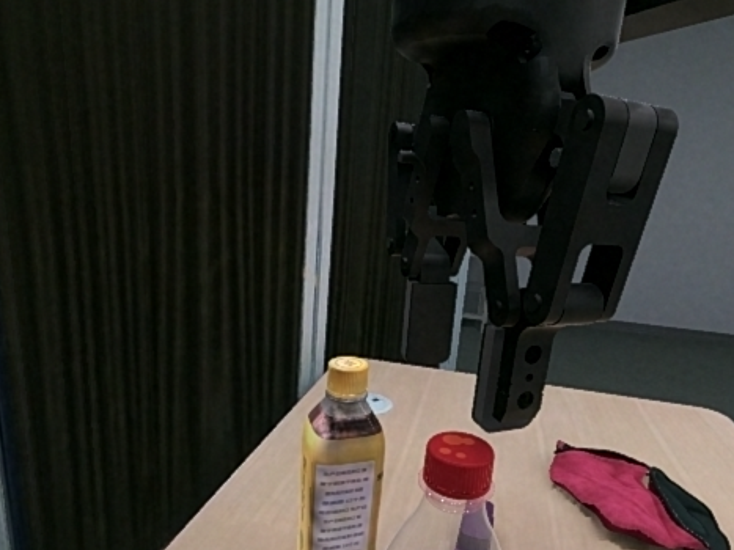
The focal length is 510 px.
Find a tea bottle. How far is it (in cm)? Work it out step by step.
Pixel: (340, 541)
Endpoints: (300, 501), (380, 505)
Apparent size = √((380 − 300)² + (505 − 501)²) = 80 px
Physical size ≈ 6.1 cm
Depth = focal length × physical size ÷ apparent size = 510 × 6.1 ÷ 80 = 38.9 cm
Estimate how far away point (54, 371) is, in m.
0.710
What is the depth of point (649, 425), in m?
0.807
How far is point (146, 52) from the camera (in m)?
0.678
